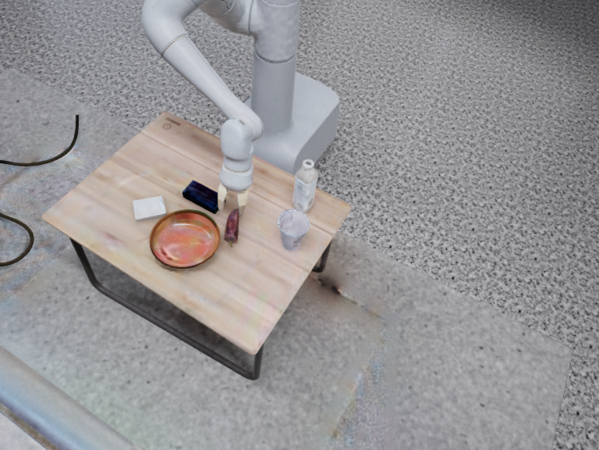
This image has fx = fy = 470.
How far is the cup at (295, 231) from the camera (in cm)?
149.4
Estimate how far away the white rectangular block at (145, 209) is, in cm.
145.7
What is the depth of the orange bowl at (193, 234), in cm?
145.3
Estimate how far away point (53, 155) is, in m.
2.19
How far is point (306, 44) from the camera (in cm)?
282.2
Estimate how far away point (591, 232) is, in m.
2.20
